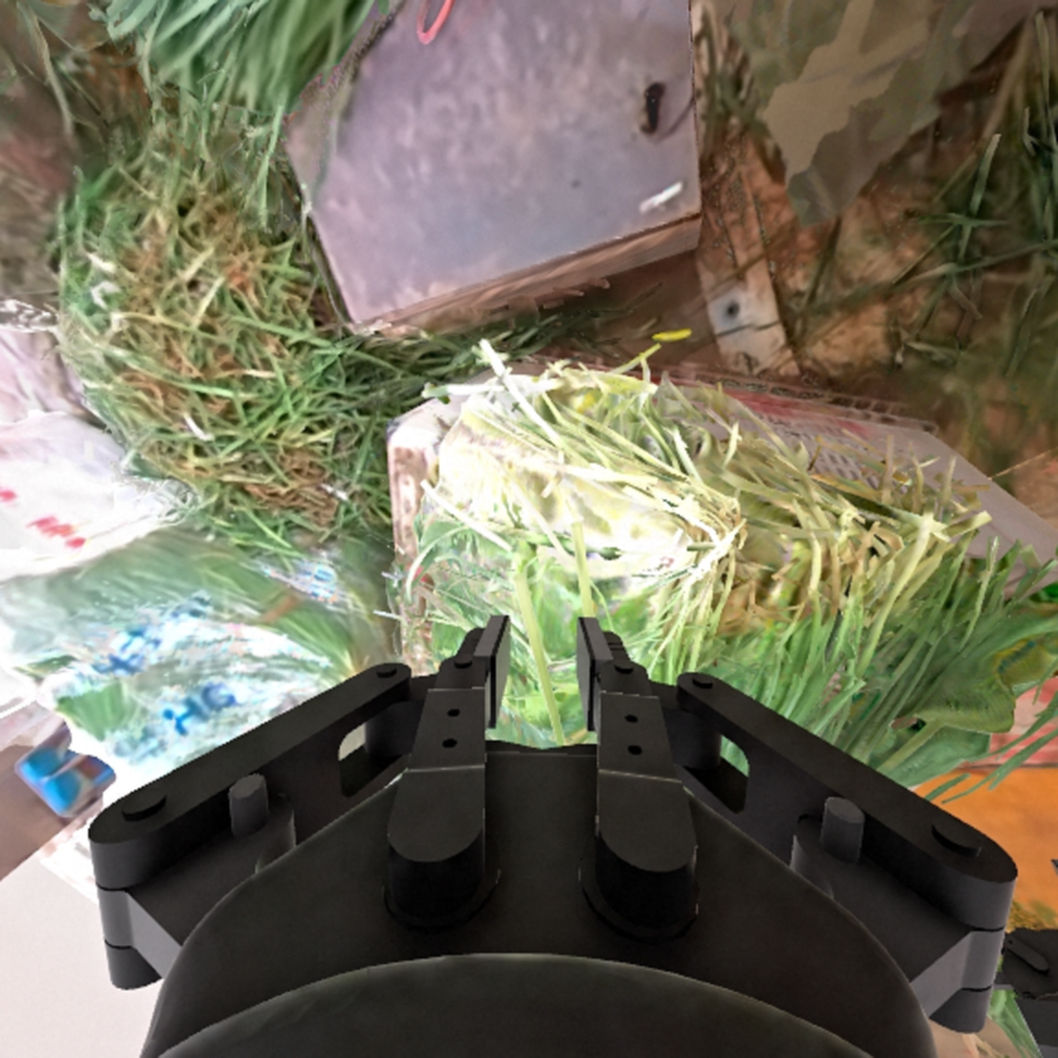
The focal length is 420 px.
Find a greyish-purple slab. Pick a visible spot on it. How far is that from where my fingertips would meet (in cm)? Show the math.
Where the fingertips would meet: at (543, 652), depth ≈ 14.9 cm
Greyish-purple slab: at (460, 160), depth ≈ 36.5 cm
Forward = object depth - fingertip depth = 36.5 - 14.9 = 21.6 cm
Right of the fingertips ≈ -6.8 cm
Down from the fingertips ≈ -36.2 cm
Total distance = sqrt(forward^2 + right^2 + down^2) = sqrt(21.6^2 + (-6.8)^2 + (-36.2)^2) = 42.7 cm
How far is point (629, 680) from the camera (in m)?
0.104
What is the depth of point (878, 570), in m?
0.218
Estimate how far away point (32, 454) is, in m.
0.979
